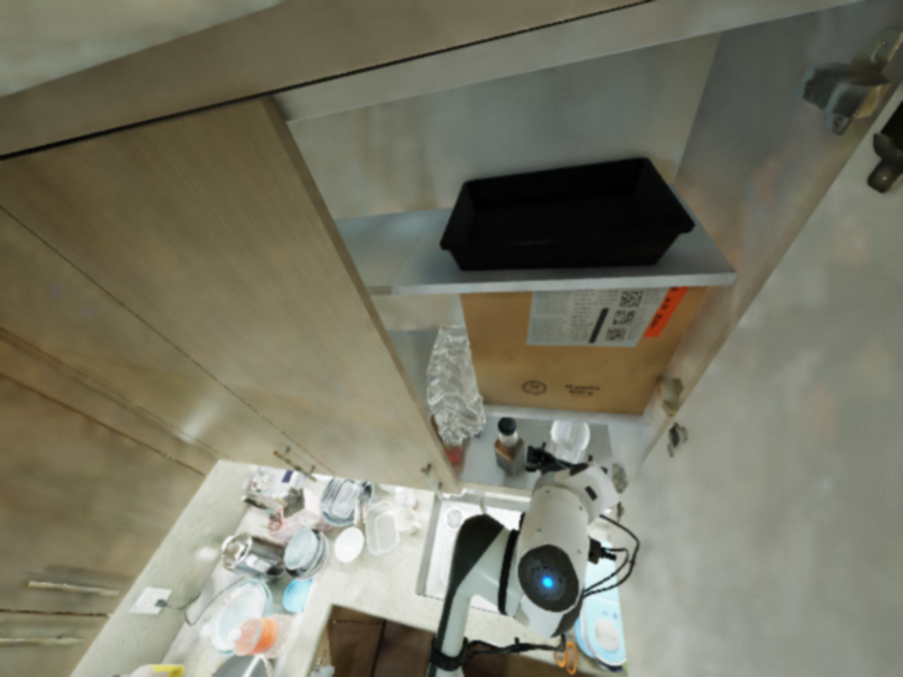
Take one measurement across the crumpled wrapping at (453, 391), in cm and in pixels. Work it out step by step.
Actual span ≈ 23.2 cm
Edges: (439, 330), (464, 438)
Apparent span = √((464 − 439)² + (438 − 330)²) = 111 px
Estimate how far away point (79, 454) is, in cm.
76.2
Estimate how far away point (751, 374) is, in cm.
27.0
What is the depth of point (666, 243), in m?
0.317
